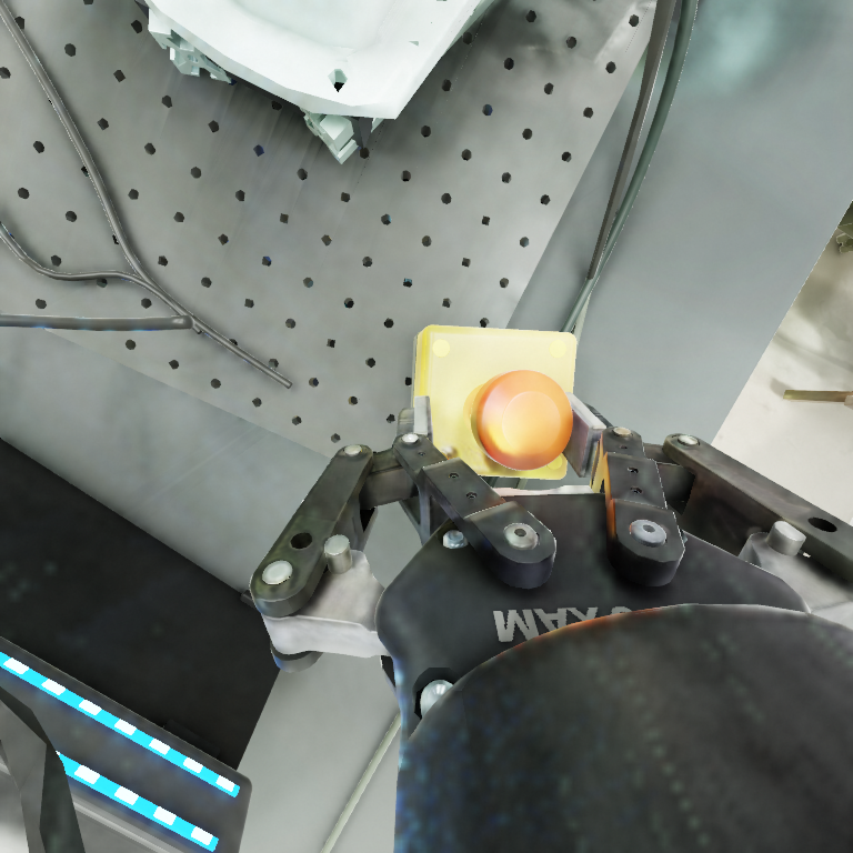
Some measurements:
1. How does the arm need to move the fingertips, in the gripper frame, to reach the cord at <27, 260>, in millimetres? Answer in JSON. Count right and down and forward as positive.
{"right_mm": -238, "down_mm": -60, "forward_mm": 62}
